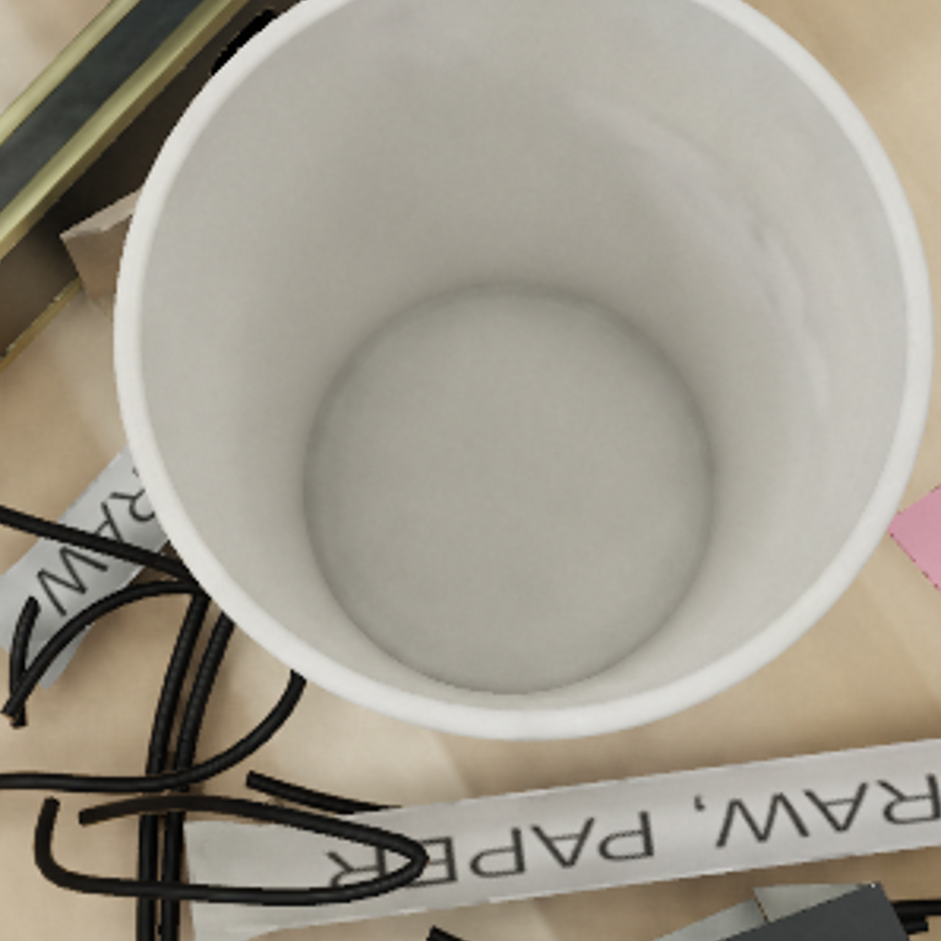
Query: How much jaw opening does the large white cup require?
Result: About 3.9 inches.
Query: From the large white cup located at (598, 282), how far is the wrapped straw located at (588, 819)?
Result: About 3.6 inches.
